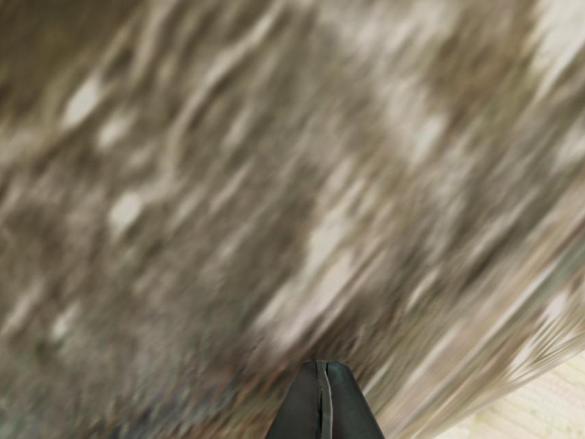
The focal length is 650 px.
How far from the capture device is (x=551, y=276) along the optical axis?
103 mm

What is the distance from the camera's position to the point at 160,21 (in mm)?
79

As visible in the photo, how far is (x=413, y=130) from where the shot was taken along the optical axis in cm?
8.3

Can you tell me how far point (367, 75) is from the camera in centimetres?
8.0

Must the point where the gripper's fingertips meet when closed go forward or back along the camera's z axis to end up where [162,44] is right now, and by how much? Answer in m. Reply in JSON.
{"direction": "back", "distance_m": 0.017}

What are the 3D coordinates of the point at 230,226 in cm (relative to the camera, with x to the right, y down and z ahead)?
(-0.8, 0.1, 8.7)

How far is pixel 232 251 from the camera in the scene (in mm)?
89

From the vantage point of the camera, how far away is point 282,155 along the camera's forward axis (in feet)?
0.275

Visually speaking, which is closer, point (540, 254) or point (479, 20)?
point (479, 20)

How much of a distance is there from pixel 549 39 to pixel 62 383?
8.2cm

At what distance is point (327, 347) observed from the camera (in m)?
0.099

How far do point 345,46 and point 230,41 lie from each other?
0.014 m

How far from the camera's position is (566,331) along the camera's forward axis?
0.119m

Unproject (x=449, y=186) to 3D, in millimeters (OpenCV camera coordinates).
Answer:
(21, -4, 88)

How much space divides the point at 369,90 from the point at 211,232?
2.8 centimetres

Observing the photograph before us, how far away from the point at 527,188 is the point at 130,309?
0.191 feet

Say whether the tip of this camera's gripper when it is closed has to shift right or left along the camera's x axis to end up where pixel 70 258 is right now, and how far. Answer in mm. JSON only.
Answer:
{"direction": "left", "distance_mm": 34}

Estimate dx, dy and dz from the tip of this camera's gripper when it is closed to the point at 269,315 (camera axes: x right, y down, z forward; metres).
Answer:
(-0.007, -0.013, -0.003)

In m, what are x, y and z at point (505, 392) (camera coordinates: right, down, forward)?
(0.045, 0.037, 0.136)

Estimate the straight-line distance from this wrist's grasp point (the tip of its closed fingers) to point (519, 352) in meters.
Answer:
0.043

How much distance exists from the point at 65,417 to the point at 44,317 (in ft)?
0.057

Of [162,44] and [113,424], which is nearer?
[162,44]

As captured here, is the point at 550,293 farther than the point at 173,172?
Yes

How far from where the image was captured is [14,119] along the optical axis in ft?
0.278
